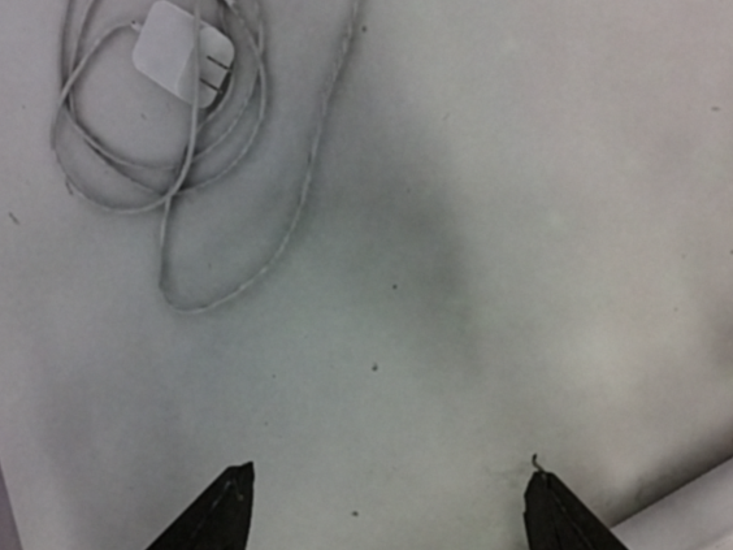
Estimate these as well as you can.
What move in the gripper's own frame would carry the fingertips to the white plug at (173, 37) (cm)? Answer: left: 11.7 cm / up: 11.4 cm / forward: 18.1 cm
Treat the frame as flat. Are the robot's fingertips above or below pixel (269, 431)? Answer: below
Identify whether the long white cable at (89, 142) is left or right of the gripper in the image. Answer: left
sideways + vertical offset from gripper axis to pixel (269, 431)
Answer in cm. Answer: left: 7.0 cm / down: 10.7 cm
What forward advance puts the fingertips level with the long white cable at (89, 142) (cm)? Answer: around 21.4 cm
